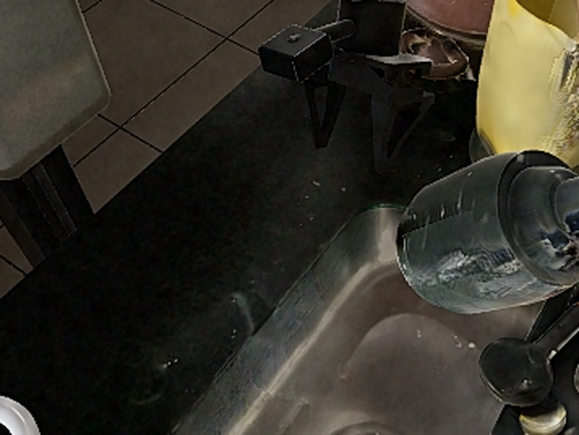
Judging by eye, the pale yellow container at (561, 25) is 64.0 cm from the camera.
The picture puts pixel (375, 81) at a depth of 54.7 cm.
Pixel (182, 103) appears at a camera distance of 201.2 cm.
